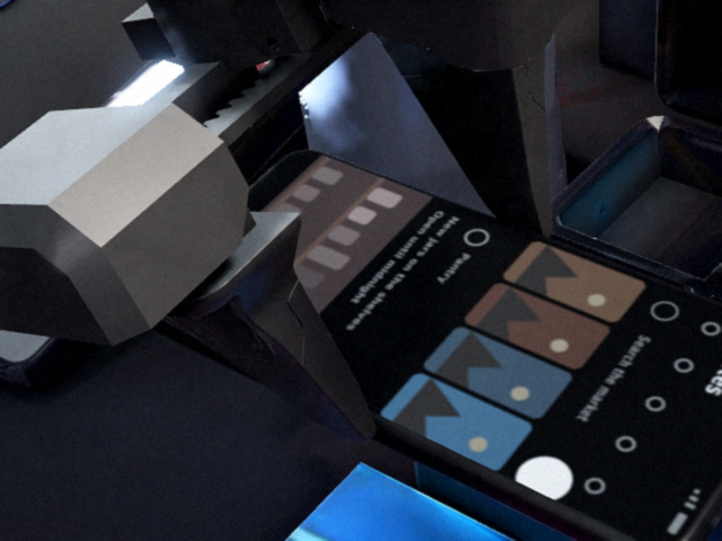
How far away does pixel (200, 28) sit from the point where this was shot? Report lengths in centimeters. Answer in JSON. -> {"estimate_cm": 29.5}
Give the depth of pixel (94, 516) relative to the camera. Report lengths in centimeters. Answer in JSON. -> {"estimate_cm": 47.7}
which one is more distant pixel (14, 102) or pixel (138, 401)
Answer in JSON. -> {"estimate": "pixel (14, 102)"}
